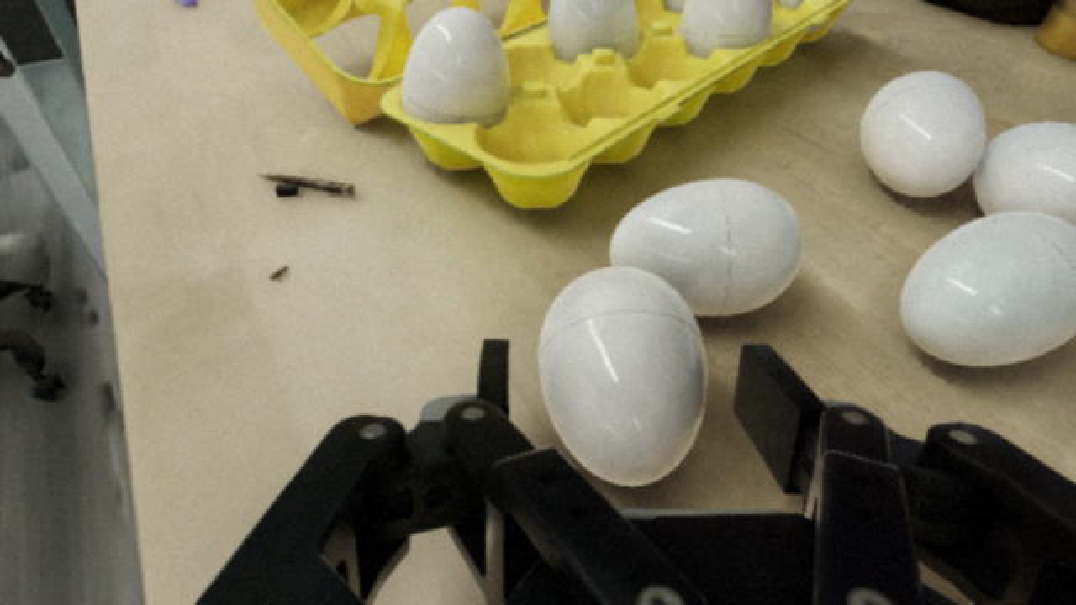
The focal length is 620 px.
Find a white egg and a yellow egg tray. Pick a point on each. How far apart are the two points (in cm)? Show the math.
White egg: at (992, 264), depth ≈ 17.8 cm
Yellow egg tray: at (609, 106), depth ≈ 28.9 cm
Gap in the image plane ≈ 12.6 cm
Depth gap = 28.9 - 17.8 = 11.1 cm
Straight-line distance = sqrt(gap in the image plane^2 + depth gap^2) = sqrt(12.6^2 + 11.1^2) = 16.8 cm
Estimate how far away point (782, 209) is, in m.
0.19
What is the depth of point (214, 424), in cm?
18.0
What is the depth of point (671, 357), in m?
0.15
